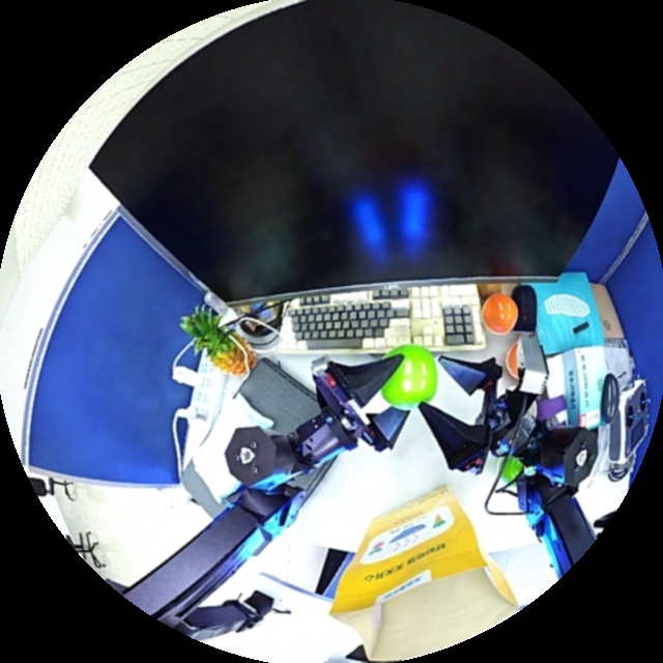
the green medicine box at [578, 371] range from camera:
0.226 m
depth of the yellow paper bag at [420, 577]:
0.094 m
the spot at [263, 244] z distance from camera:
0.275 m
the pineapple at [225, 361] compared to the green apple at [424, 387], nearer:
the green apple
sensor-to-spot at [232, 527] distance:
0.170 m
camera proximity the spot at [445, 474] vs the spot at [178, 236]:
the spot at [178, 236]
